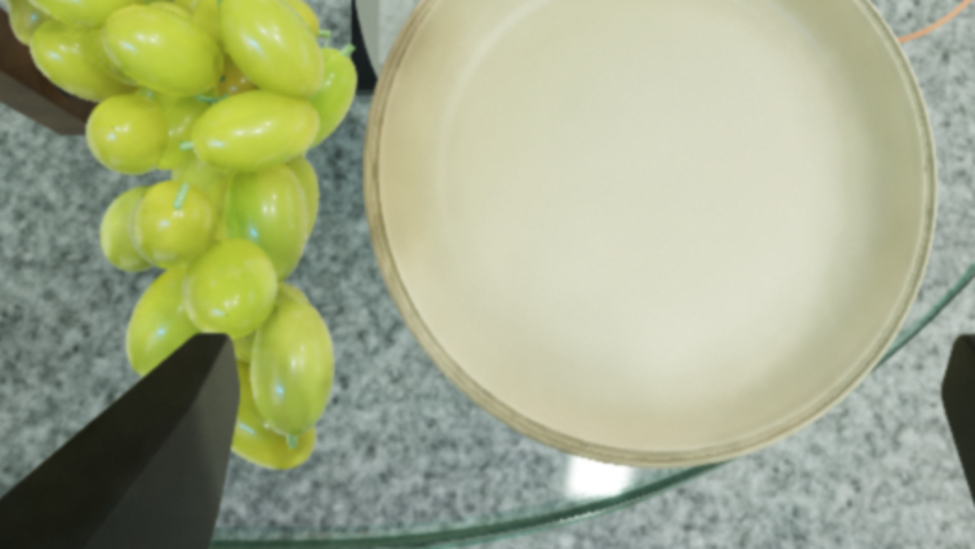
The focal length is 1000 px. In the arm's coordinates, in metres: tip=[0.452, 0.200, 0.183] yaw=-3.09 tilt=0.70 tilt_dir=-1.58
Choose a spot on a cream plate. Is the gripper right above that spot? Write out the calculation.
Cream plate: pixel (644, 213)
Going straight down, the gripper lands at: (500, 355)
Error right in the image ≈ 0.053 m
Error up in the image ≈ 0.050 m
Image right, in the arm's axes = (cos(yaw), sin(yaw)) = (cos(-3.09), sin(-3.09)) = (-0.999, -0.052)
Image up, in the arm's axes = (-sin(yaw), cos(yaw)) = (0.052, -0.999)
Move = error right × image right + error up × image up = 0.053 × (-0.999, -0.052) + 0.050 × (0.052, -0.999) = (-0.050, -0.053) m
New position = tip + move = (0.452, 0.200) + (-0.050, -0.053) = (0.402, 0.147) m
Distance to move = √((-0.050)² + (-0.053)²) = 0.073 m
Lined up (within 0.02 m)? 0.073 ≥ 0.02, so no
